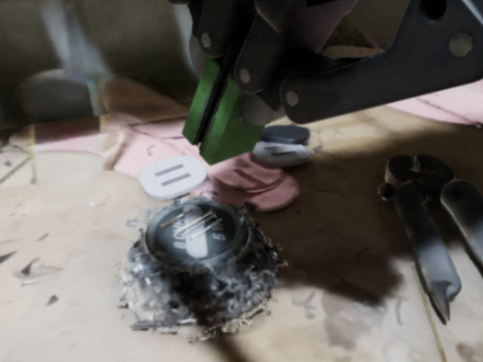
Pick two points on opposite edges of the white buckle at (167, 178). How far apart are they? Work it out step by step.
Actual span ≈ 4.7 cm
Edges: (142, 187), (204, 167)
Apparent span = √((204 − 142)² + (187 − 167)²) = 65 px
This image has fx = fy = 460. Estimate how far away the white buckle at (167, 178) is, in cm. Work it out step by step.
Distance from the camera = focal length × actual span / apparent span = 460 × 4.7 / 65 = 33.3 cm
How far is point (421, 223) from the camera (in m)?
0.264
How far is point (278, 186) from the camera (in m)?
0.325
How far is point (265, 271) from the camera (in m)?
0.237
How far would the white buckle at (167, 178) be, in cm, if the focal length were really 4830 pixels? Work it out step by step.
Distance from the camera = focal length × actual span / apparent span = 4830 × 4.7 / 65 = 349.2 cm
